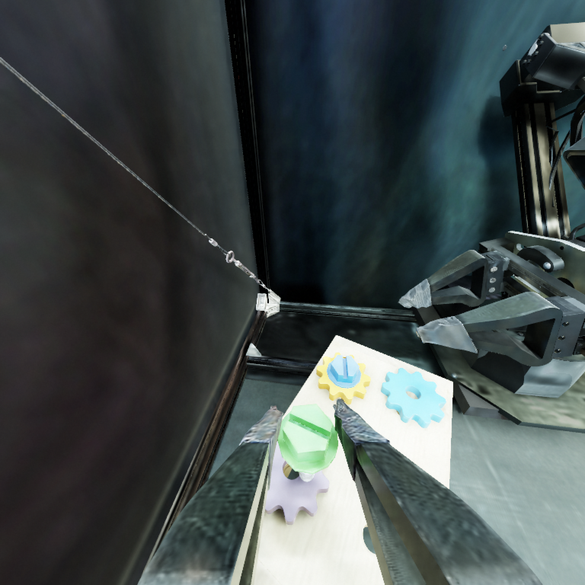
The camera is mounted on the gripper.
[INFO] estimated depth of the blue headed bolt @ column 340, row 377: 21 cm
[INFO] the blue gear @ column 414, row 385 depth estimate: 21 cm
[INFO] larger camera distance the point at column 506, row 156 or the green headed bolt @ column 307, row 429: The point at column 506, row 156
